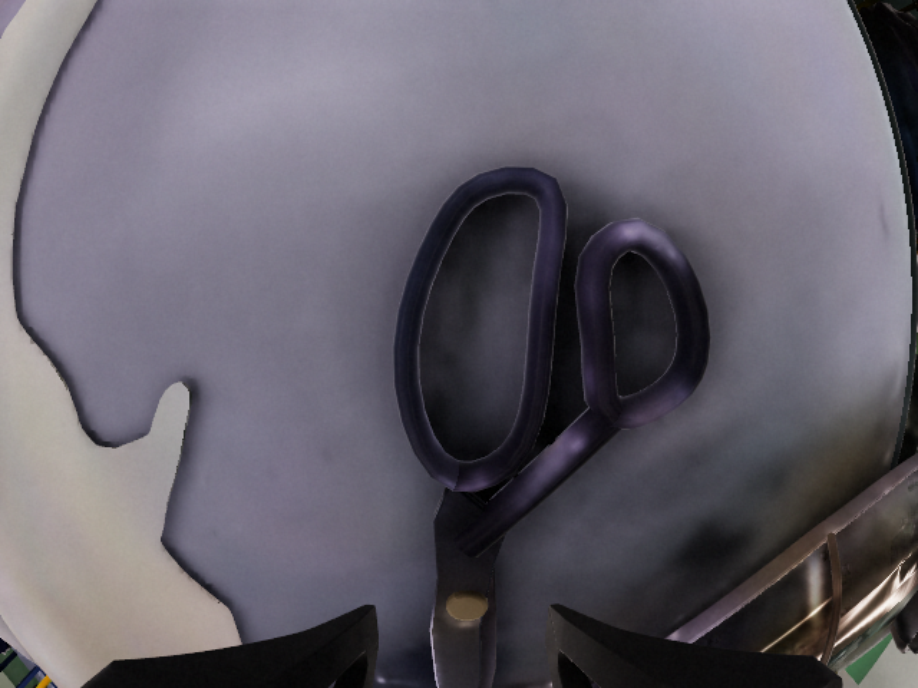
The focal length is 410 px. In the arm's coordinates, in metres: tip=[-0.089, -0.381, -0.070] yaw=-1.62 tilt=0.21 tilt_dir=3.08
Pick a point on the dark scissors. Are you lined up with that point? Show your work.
Dark scissors: pixel (465, 539)
Going straight down, the gripper lands at: (462, 601)
Error right in the image ≈ 0.001 m
Error up in the image ≈ 0.023 m
Image right, in the arm's axes = (cos(yaw), sin(yaw)) = (cos(-1.62), sin(-1.62)) = (-0.049, -0.999)
Image up, in the arm's axes = (-sin(yaw), cos(yaw)) = (0.999, -0.049)
Move = error right · image right + error up · image up = 0.001 · (-0.049, -0.999) + 0.023 · (0.999, -0.049) = (0.023, -0.002) m
Target = tip + move = (-0.089, -0.381) + (0.023, -0.002) = (-0.066, -0.383) m
Distance to move = √(0.023² + (-0.002)²) = 0.023 m
Lined up (within 0.02 m)? 0.023 ≥ 0.02, so no
